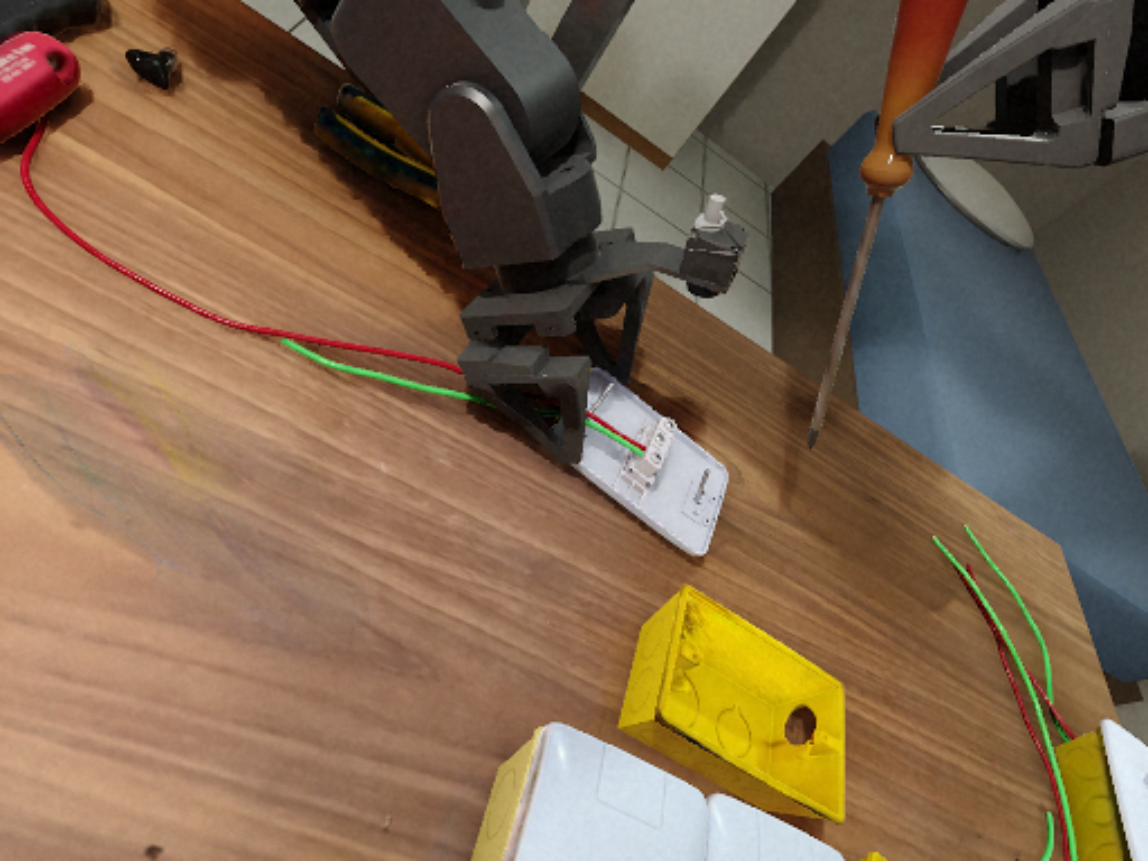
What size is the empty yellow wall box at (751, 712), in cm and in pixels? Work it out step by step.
Real size ~ 11.8 cm
Opposite edges: (636, 647), (845, 765)
Apparent size = sqrt((845 - 636)**2 + (765 - 647)**2) = 240 px
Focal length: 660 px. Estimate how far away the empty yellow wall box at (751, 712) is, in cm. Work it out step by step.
Distance from the camera = focal length * real size / apparent size = 660 * 11.8 / 240 = 32.5 cm
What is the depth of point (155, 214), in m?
0.34
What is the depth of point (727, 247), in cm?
29.8
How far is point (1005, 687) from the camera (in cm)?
51.9
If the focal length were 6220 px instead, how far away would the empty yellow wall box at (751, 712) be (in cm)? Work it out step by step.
Distance from the camera = focal length * real size / apparent size = 6220 * 11.8 / 240 = 305.8 cm
